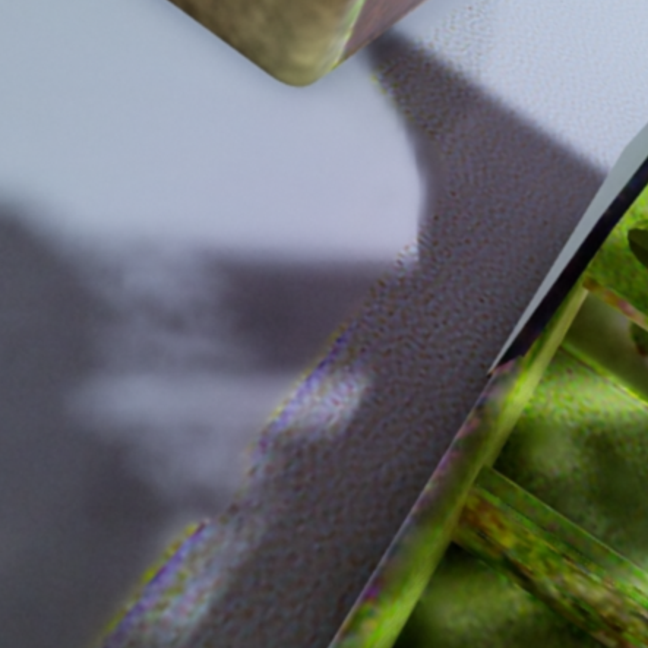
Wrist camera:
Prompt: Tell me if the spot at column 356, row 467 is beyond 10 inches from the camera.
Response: no

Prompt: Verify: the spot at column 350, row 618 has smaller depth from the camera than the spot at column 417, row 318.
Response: yes

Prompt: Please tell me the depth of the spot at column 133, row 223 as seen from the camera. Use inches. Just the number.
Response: 7.9

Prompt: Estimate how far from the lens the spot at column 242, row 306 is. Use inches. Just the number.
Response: 7.7

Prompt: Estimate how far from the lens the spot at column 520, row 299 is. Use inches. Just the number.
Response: 8.7

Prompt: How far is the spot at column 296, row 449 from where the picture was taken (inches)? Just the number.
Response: 7.1

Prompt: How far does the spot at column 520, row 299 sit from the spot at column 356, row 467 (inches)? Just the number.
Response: 2.6

